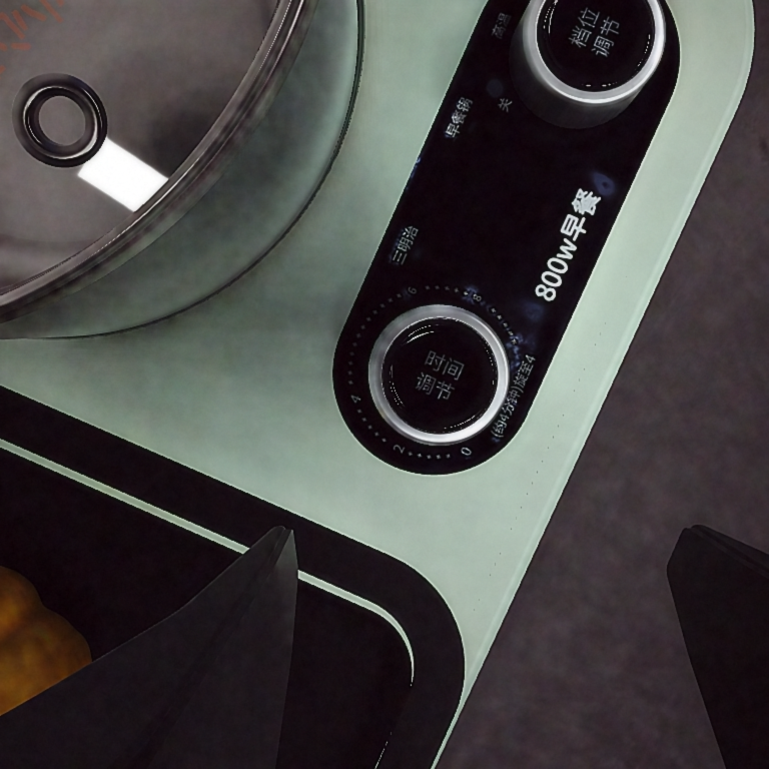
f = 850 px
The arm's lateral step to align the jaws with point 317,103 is three centimetres to the left.
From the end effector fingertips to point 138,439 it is twelve centimetres.
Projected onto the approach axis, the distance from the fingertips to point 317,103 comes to nine centimetres.
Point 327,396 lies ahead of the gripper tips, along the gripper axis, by eight centimetres.
